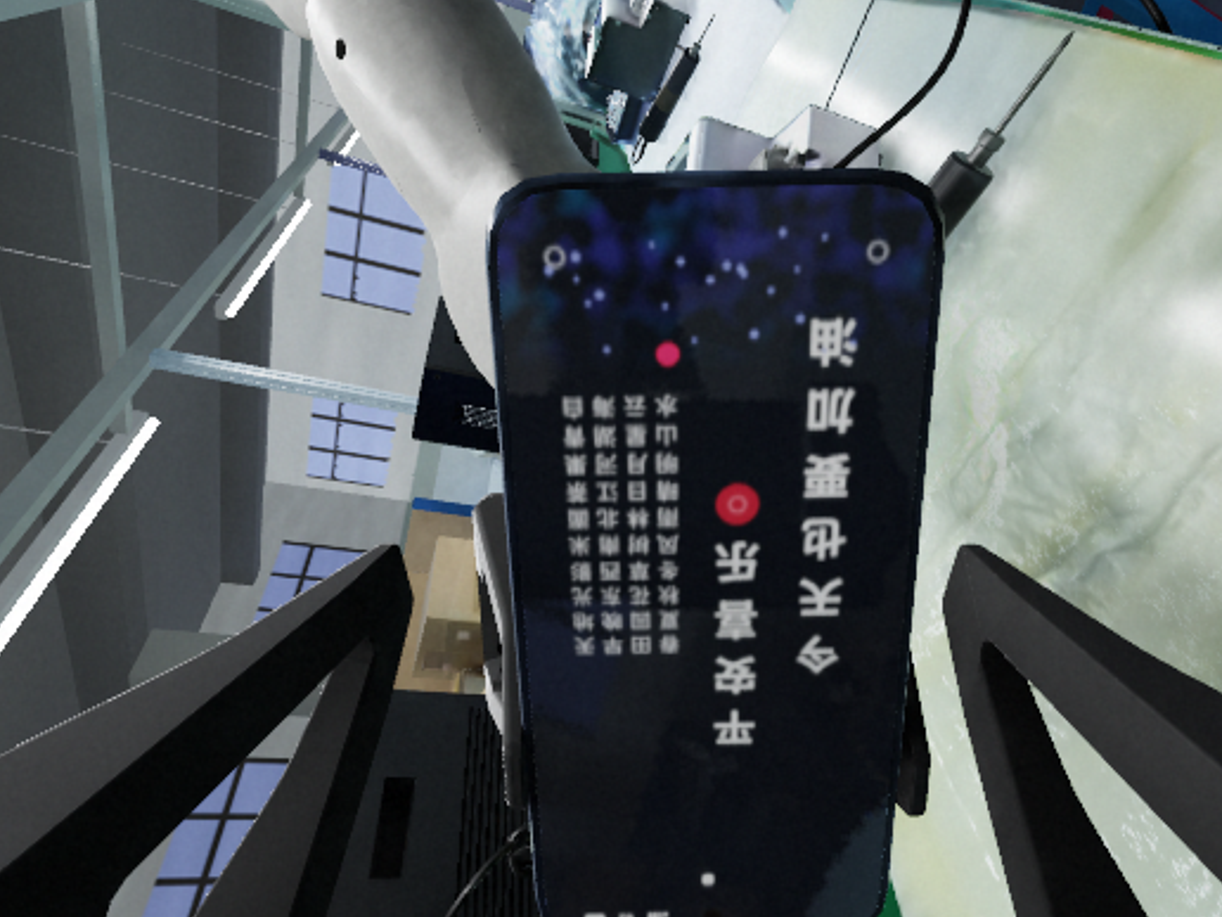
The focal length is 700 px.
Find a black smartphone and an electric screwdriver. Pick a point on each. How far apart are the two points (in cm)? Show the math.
Black smartphone: pixel (754, 802), depth ≈ 14.1 cm
Electric screwdriver: pixel (664, 98), depth ≈ 118.9 cm
Difference in the image plane ≈ 64.0 cm
Depth difference = 118.9 - 14.1 = 104.8 cm
Total distance = √(difference in the image plane² + depth difference²) = √(64.0² + 104.8²) = 122.8 cm
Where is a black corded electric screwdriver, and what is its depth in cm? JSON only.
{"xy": [955, 181], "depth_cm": 43.6}
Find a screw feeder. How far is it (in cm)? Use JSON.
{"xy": [652, 34], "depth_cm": 124.7}
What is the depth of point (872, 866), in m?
0.15
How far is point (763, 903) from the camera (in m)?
0.15
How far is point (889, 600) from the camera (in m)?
0.13
